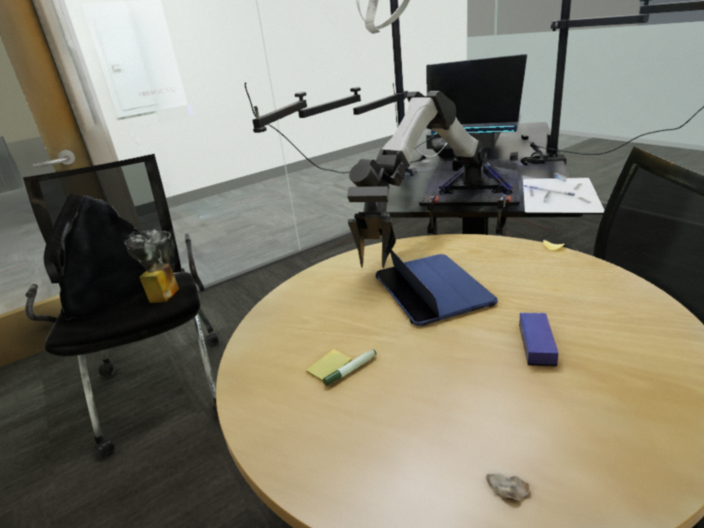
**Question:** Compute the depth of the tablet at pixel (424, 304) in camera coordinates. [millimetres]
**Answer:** Approx. 1008 mm.

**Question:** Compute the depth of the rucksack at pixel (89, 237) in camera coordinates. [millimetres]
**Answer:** Approx. 1603 mm.

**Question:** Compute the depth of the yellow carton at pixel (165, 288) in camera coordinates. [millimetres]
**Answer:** Approx. 1656 mm.

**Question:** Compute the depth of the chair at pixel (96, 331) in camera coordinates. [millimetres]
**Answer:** Approx. 1540 mm.

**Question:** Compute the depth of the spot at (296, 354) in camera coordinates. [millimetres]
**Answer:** Approx. 922 mm.

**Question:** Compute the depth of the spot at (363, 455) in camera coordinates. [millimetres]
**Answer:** Approx. 689 mm.

